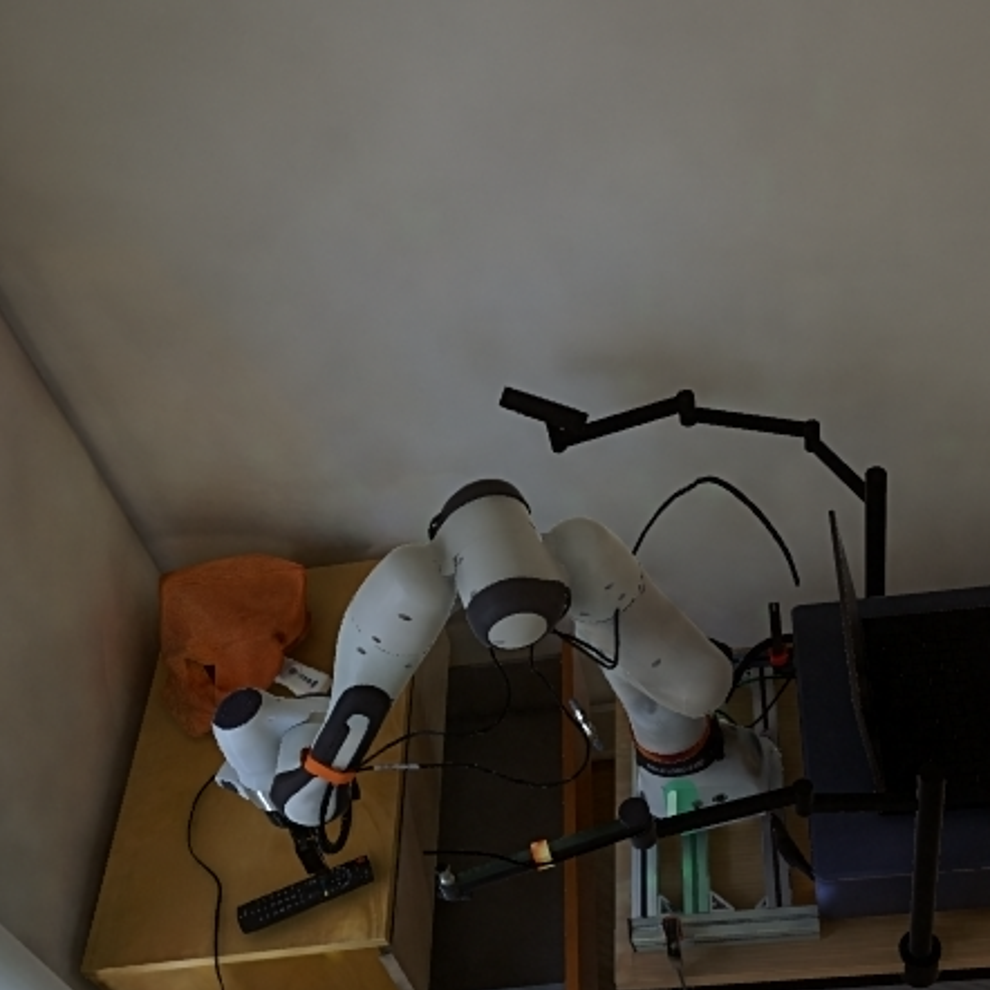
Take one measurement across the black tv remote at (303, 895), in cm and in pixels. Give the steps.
Actual span ≈ 21.2 cm
Edges: (237, 922), (371, 869)
Span in the image = √((371 − 237)² + (922 − 869)²) = 144 px
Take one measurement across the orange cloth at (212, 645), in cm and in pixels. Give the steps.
Actual span ≈ 23.7 cm
Edges: (161, 647), (299, 642)
Span in the image = √((299 − 161)² + (647 − 642)²) = 138 px
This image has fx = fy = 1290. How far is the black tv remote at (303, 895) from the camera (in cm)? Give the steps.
Depth = focal length × actual span / span in the image = 1290 × 21.2 / 144 = 189.9 cm
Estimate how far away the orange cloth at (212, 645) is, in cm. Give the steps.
Depth = focal length × actual span / span in the image = 1290 × 23.7 / 138 = 221.5 cm
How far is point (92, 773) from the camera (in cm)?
214.3
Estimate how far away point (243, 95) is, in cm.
181.6
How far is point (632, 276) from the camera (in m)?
2.07
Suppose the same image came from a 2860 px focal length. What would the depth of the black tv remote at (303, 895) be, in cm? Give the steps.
Depth = focal length × actual span / span in the image = 2860 × 21.2 / 144 = 421.1 cm
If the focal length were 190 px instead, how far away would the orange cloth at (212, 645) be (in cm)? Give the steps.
Depth = focal length × actual span / span in the image = 190 × 23.7 / 138 = 32.6 cm
